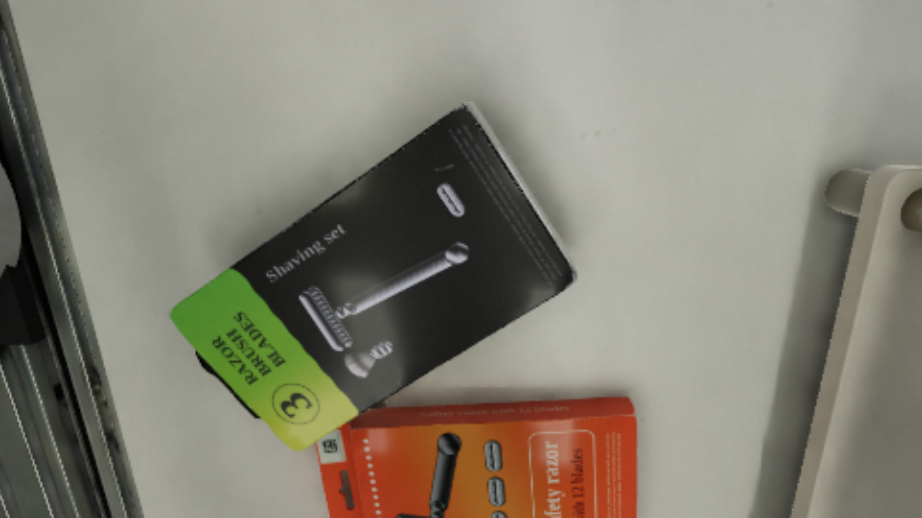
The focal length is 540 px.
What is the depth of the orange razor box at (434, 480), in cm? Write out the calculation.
True size ≈ 20.0 cm
Endpoints: (324, 485), (636, 471)
Size in the image = sqrt((636 - 324)^2 + (485 - 471)^2) = 312 px
Distance from the camera = focal length * true size / size in the image = 540 * 20.0 / 312 = 34.6 cm
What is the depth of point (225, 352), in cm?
27.3
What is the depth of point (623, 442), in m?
0.331
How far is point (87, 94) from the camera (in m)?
0.282
